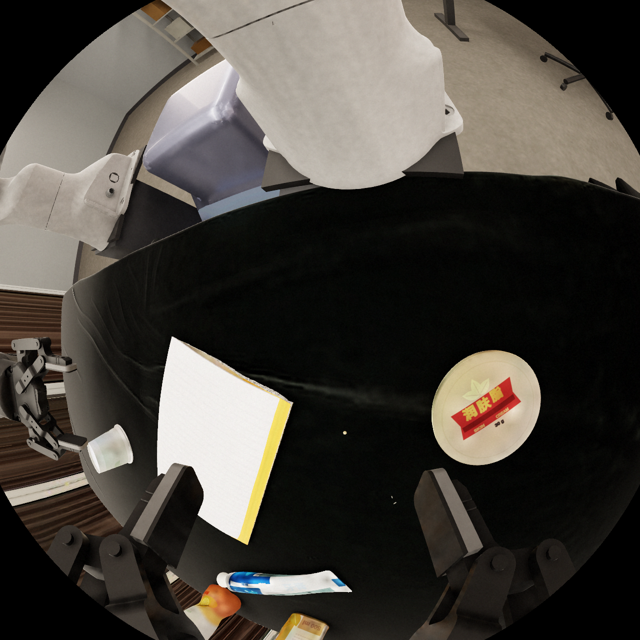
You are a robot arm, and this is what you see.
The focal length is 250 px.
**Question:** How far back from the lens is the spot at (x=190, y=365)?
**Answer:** The camera sees the spot at (x=190, y=365) at a depth of 8.3 inches.

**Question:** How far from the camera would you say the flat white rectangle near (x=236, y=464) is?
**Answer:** The flat white rectangle near (x=236, y=464) has a depth from the camera of 7.6 inches.

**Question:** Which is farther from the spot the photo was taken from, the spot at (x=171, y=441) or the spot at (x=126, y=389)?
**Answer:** In terms of distance to the camera, between the spot at (x=171, y=441) and the spot at (x=126, y=389) the larger belongs to the spot at (x=126, y=389).

